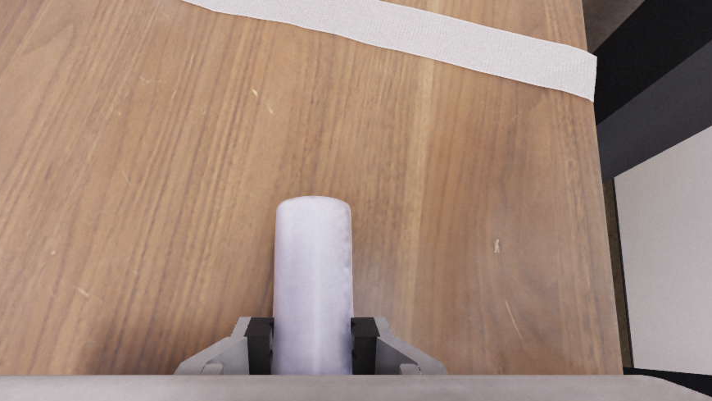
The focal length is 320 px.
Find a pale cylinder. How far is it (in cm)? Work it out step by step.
Location: (324, 262)
Endpoints: (273, 284), (352, 286)
Apparent size = sqrt((352 - 273)**2 + (286 - 284)**2) = 79 px
Physical size ~ 3.3 cm
Distance from the camera = focal length * physical size / apparent size = 320 * 3.3 / 79 = 13.4 cm
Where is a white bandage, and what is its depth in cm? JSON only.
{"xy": [348, 19], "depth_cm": 23.0}
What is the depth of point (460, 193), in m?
0.189
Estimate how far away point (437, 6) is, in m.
0.236
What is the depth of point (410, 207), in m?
0.186
